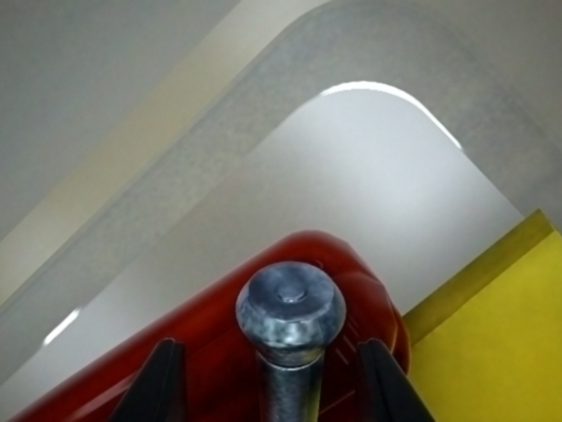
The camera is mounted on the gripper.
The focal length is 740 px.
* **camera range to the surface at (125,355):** 101 millimetres.
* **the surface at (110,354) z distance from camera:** 104 millimetres.
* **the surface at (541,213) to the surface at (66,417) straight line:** 72 millimetres.
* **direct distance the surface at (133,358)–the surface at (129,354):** 1 millimetre.
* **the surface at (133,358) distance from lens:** 100 millimetres.
